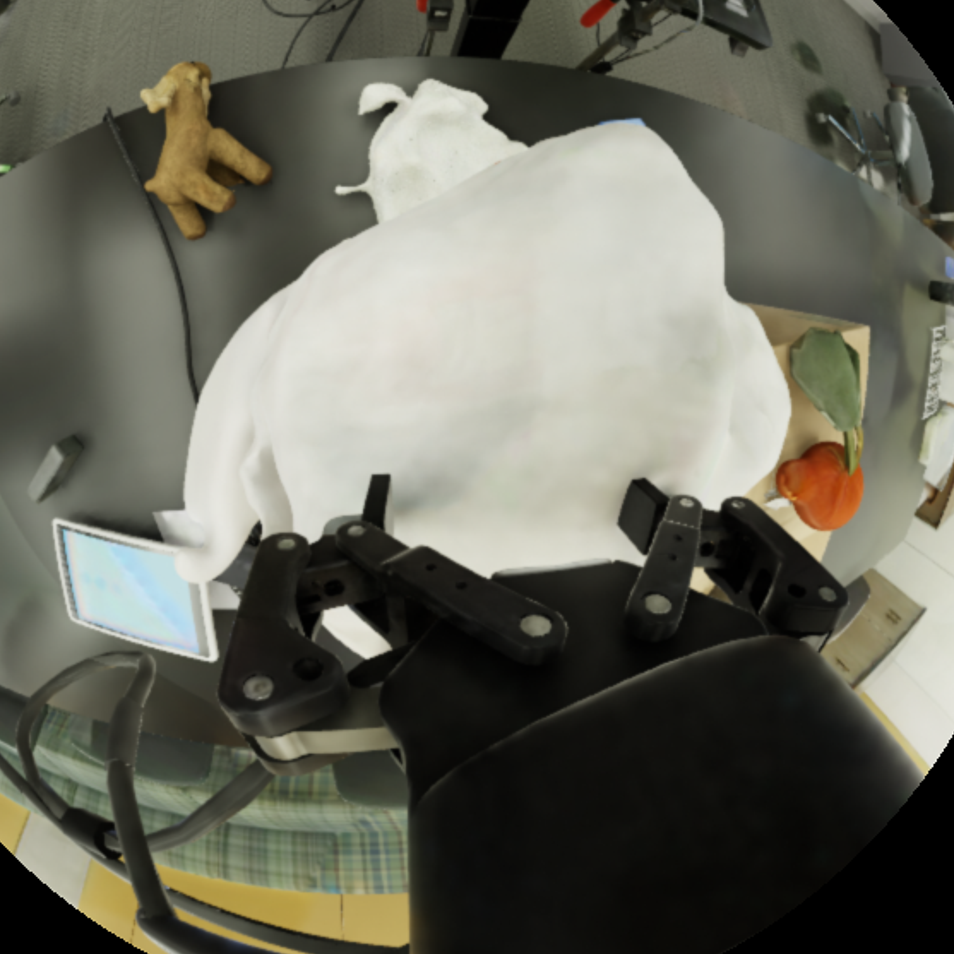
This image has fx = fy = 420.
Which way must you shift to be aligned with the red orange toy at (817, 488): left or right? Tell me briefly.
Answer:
My answer: right.
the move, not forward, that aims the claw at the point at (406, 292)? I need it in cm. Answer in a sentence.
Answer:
The move is 3.7 centimetres left and 7.4 centimetres up.
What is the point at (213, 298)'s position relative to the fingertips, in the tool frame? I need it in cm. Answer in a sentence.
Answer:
You'd move 26.7 centimetres left, 8.1 centimetres up and 30.5 centimetres forward.
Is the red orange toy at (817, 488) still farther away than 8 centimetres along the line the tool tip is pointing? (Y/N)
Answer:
N
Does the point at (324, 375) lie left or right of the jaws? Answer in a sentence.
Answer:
Pretty sure it's left.
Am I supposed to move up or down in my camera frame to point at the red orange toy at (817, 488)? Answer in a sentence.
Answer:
It has to go down to point at the red orange toy at (817, 488).
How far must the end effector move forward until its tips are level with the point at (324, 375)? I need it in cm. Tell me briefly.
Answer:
The point at (324, 375): 5.0 centimetres.
